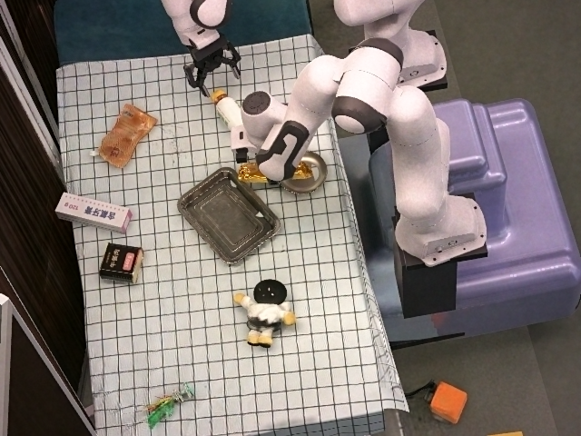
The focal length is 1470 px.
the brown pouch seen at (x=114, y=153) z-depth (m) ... 3.86
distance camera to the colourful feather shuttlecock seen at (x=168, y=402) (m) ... 3.52
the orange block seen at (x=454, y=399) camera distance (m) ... 4.20
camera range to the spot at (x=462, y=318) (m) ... 4.06
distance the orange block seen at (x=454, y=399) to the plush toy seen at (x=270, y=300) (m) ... 0.87
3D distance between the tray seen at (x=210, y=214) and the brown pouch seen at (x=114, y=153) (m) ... 0.32
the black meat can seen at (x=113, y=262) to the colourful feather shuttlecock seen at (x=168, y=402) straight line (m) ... 0.39
